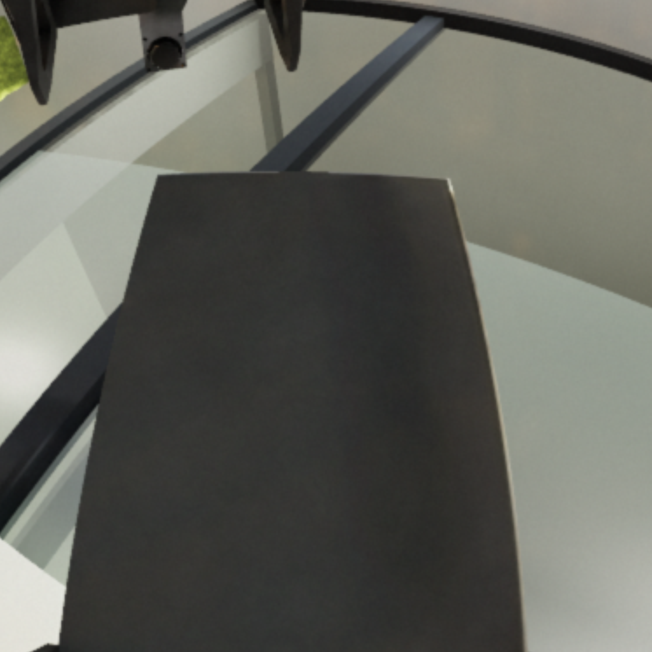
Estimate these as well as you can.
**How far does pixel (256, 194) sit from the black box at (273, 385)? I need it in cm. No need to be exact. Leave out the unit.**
7

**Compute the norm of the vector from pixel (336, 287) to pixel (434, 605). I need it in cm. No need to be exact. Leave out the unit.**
8

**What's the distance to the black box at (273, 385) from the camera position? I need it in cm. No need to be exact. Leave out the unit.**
13

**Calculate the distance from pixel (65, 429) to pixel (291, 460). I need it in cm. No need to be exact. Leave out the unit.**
50

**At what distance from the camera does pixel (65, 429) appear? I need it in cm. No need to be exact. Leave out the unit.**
54

